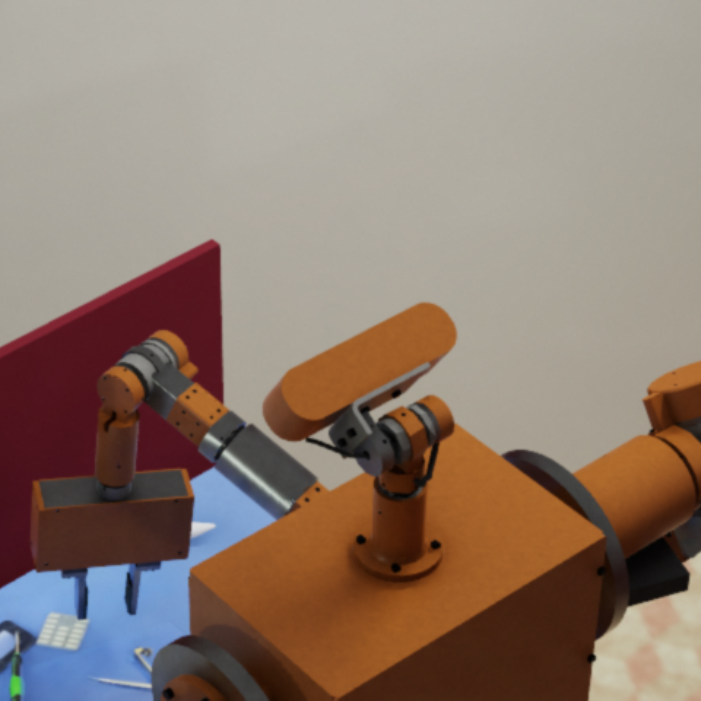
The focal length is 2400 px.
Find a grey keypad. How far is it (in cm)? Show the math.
Location: (54, 631)
Endpoints: (44, 627), (82, 634)
Size in the image = sqrt((82 - 44)**2 + (634 - 627)**2) = 39 px
Real size ~ 4.3 cm
Depth = focal length * real size / size in the image = 2400 * 4.3 / 39 = 264.6 cm
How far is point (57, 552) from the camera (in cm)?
241.8
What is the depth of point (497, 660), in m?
1.803
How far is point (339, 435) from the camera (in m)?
1.727
